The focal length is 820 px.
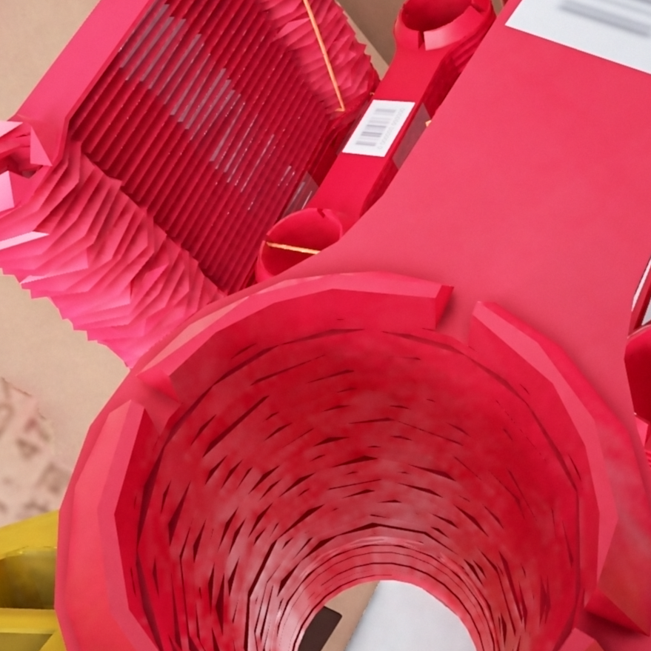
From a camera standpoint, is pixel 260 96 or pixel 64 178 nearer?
pixel 64 178

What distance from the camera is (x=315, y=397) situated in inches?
2.65

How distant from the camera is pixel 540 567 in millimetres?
66

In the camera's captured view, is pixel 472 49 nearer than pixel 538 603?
No

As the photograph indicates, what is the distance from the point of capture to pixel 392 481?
0.088m

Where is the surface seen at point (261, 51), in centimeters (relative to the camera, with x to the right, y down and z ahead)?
(-2.0, -8.7, 26.1)

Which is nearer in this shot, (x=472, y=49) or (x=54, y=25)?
(x=472, y=49)

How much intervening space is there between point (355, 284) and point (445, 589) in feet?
0.255

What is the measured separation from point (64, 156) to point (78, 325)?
0.052 metres

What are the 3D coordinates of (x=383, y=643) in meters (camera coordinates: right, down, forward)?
(0.031, 0.170, 0.438)

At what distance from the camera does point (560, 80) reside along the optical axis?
68 mm

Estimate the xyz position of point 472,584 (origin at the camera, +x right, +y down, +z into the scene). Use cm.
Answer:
(1.8, 3.2, 10.2)

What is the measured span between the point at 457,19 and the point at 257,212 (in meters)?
0.102

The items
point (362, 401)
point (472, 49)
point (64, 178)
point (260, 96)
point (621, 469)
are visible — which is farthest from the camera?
point (472, 49)

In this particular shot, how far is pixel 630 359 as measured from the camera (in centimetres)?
20.3

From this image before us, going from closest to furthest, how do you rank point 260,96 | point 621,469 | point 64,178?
point 621,469
point 64,178
point 260,96

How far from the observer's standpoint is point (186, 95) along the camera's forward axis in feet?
0.784

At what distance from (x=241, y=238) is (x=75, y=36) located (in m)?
0.077

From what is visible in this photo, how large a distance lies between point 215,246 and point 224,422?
0.196m

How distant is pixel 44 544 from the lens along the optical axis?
7.7 cm

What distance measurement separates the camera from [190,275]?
240 millimetres

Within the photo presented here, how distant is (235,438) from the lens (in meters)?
0.065

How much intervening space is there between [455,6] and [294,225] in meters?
0.117
